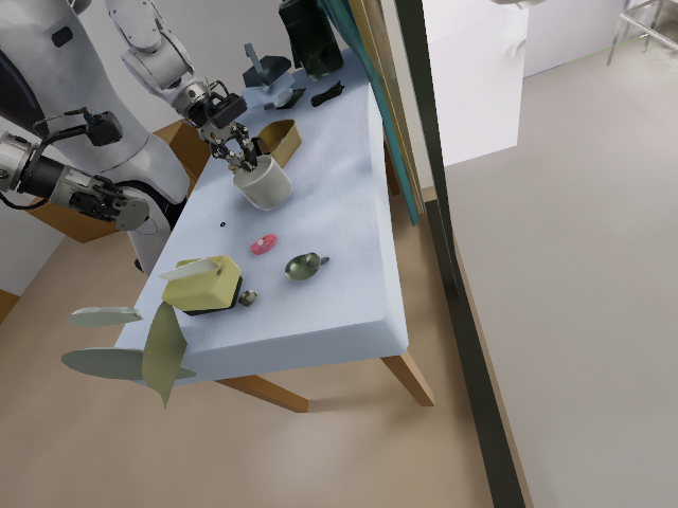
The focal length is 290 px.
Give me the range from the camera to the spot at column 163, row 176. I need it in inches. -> 35.4
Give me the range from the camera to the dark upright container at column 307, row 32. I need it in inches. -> 38.1
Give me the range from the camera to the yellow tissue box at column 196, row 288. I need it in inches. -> 19.5
